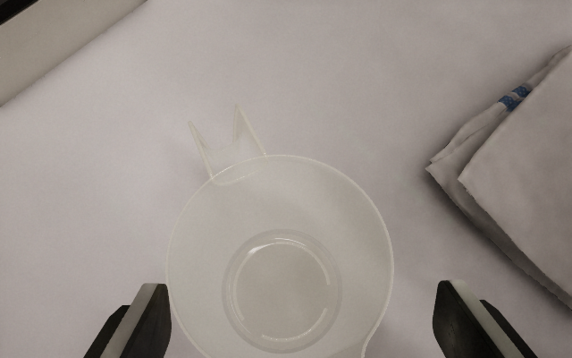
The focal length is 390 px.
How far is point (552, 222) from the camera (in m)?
0.21
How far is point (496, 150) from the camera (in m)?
0.22
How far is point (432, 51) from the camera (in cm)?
28.9
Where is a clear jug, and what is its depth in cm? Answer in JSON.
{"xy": [304, 225], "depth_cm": 21.4}
